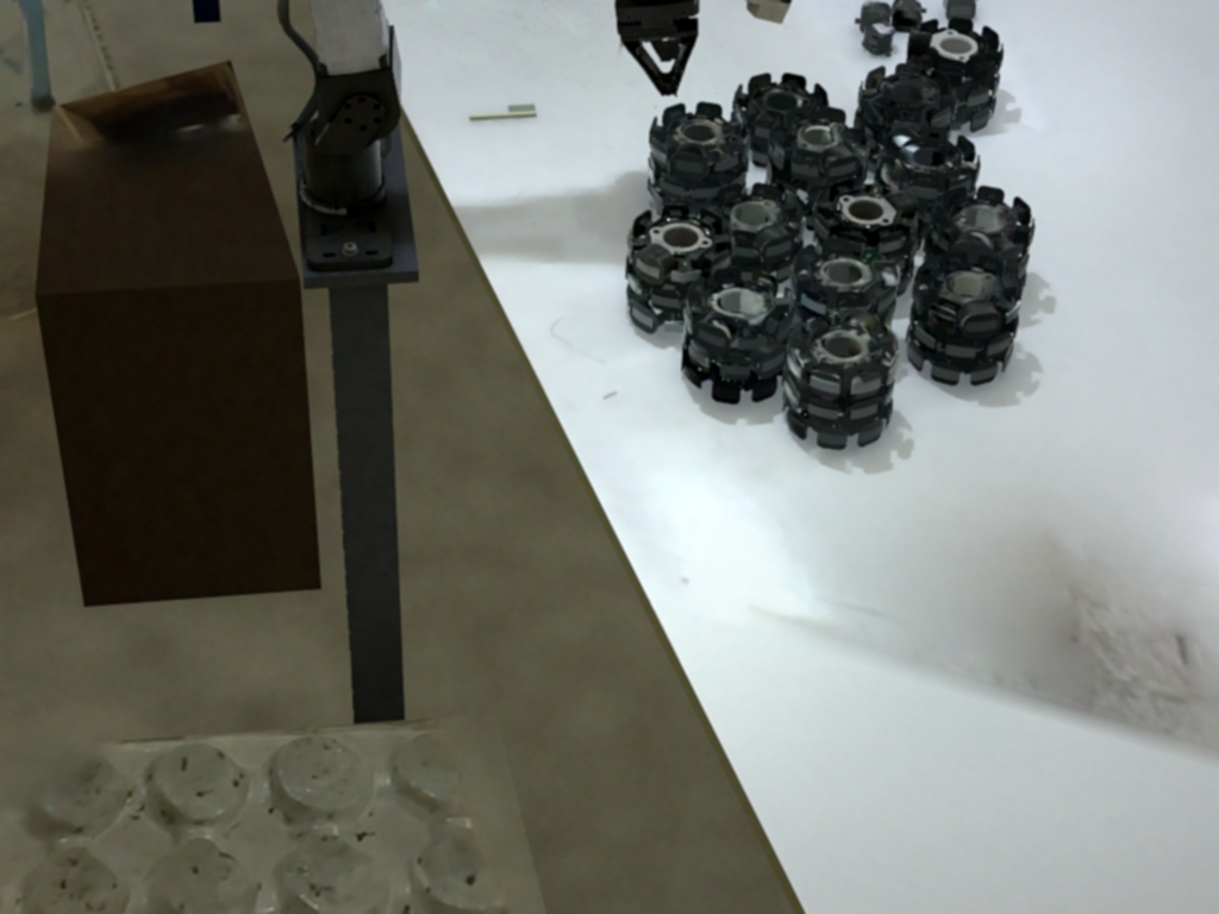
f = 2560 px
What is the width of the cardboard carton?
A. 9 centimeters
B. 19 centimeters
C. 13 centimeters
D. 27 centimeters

D.

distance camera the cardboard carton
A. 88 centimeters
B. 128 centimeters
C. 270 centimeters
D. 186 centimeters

C.

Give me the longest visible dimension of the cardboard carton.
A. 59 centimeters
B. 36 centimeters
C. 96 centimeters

A.

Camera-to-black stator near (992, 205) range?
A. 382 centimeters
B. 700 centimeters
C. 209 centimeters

C.

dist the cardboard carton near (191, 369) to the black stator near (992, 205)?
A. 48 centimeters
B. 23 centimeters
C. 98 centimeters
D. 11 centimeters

C.

